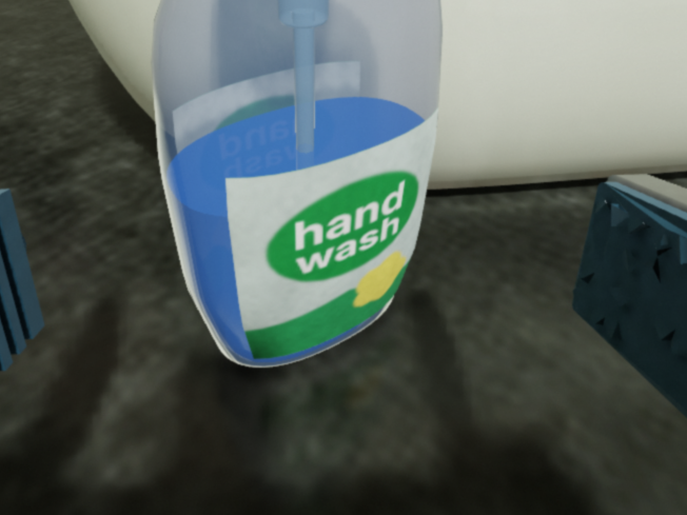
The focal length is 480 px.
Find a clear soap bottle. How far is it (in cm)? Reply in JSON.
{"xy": [247, 70], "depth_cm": 7.8}
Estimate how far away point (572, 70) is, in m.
0.139
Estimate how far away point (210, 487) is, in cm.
11.7
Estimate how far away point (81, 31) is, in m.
0.350
